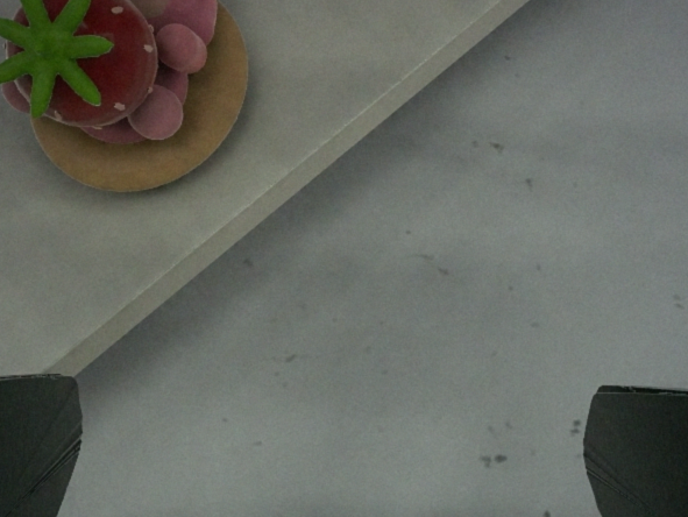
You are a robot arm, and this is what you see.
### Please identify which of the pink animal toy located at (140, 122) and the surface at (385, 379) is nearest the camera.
The pink animal toy located at (140, 122)

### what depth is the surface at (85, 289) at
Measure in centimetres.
18.2 cm

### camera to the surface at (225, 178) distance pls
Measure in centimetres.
19.4 cm

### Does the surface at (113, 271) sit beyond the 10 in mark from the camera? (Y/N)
N

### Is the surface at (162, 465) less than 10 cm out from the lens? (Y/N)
N

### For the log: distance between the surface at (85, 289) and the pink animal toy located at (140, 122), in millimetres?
45 mm

